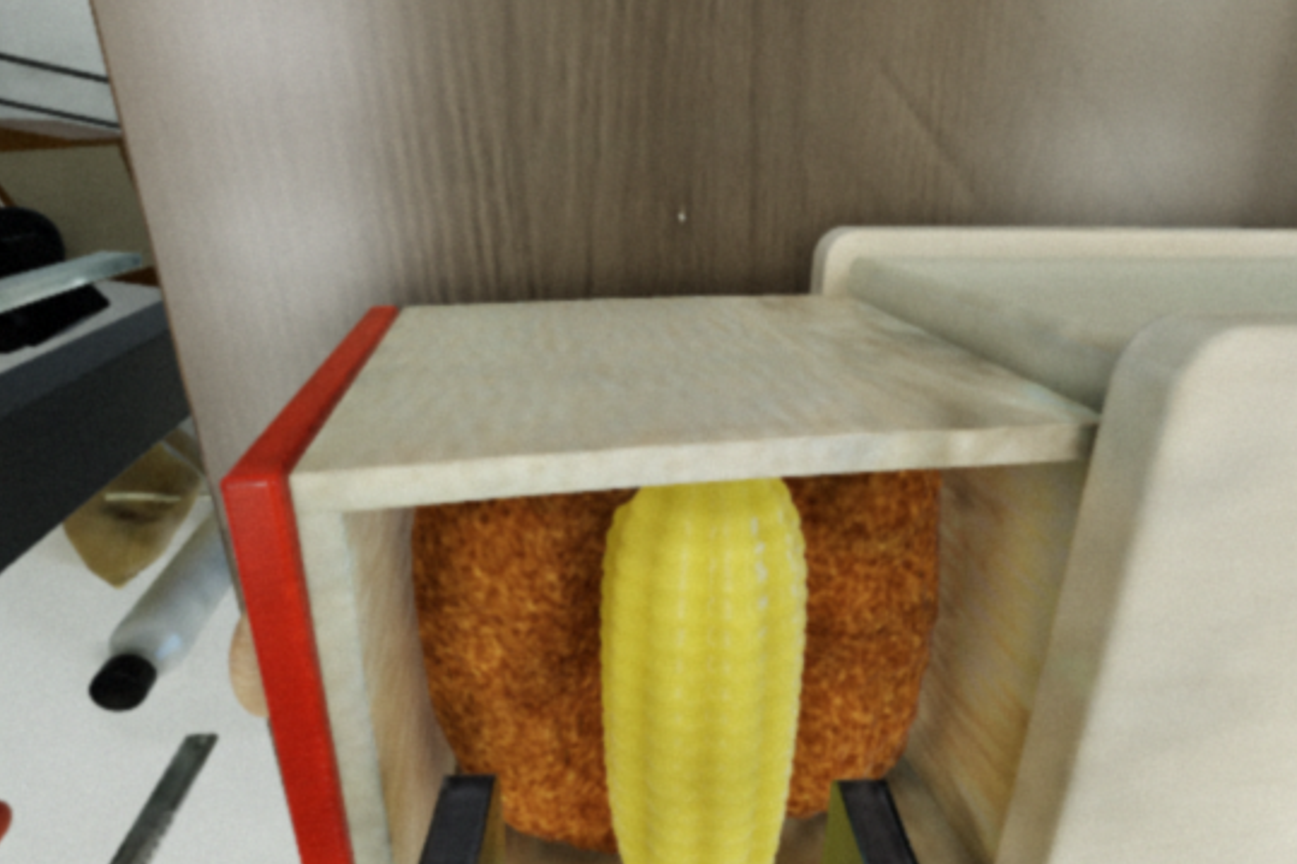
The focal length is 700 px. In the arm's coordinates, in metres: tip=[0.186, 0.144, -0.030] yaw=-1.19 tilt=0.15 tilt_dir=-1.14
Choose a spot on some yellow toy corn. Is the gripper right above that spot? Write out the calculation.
Yellow toy corn: pixel (691, 800)
Going straight down, the gripper lands at: (649, 742)
Error right in the picture ~ 0.006 m
Error up in the picture ~ -0.008 m
Picture right, in the arm's axes = (cos(yaw), sin(yaw)) = (cos(-1.19), sin(-1.19)) = (0.372, -0.928)
Picture up, in the arm's axes = (-sin(yaw), cos(yaw)) = (0.928, 0.372)
Move = error right * picture right + error up * picture up = 0.006 * (0.372, -0.928) + (-0.008) * (0.928, 0.372) = (-0.005, -0.009) m
Goal = tip + move = (0.186, 0.144) + (-0.005, -0.009) = (0.181, 0.135) m
Distance to move = sqrt((-0.005)**2 + (-0.009)**2) = 0.010 m
Lined up (within 0.02 m)? 0.010 < 0.02, so yes
